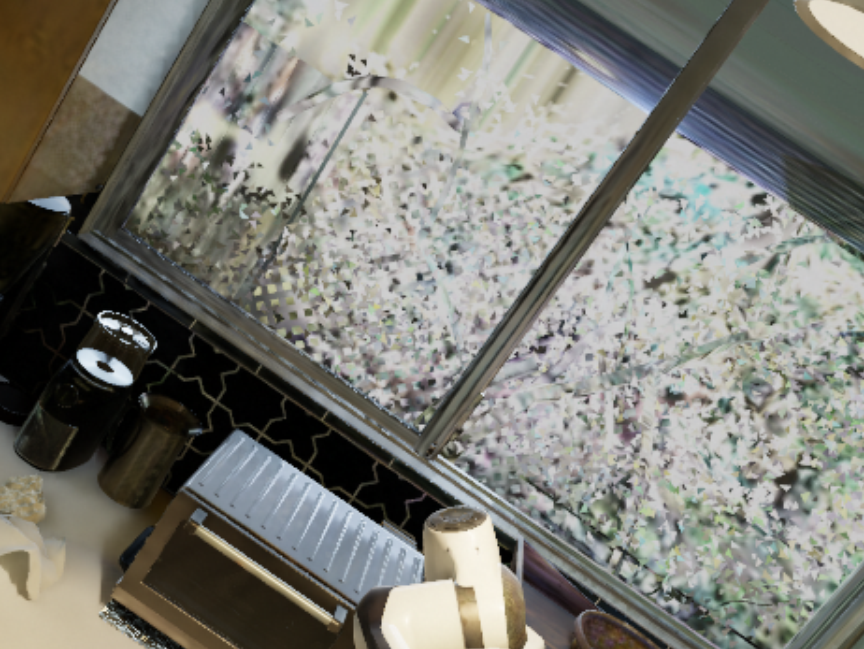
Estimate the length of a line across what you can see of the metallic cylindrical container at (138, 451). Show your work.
True size: about 21.7 cm
Edges: (107, 495), (176, 400)
Size in the image = sqrt((176 - 107)^2 + (495 - 400)^2) = 117 px
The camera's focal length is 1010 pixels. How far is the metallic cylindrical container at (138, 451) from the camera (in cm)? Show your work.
Distance from the camera = focal length * true size / size in the image = 1010 * 21.7 / 117 = 187.3 cm
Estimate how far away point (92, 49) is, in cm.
151.4
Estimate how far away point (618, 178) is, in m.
1.808
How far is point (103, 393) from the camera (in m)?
1.815
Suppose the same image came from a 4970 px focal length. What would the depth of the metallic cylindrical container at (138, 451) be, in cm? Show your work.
Distance from the camera = focal length * true size / size in the image = 4970 * 21.7 / 117 = 921.8 cm
